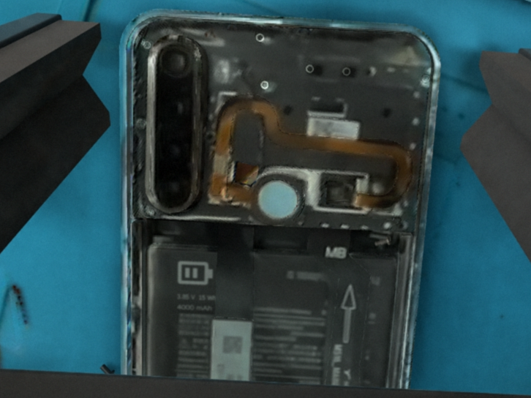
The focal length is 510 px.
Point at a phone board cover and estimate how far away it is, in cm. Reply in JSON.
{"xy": [284, 129], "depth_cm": 12.1}
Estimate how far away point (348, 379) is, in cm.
13.3
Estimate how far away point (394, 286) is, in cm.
13.3
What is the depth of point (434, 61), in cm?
11.9
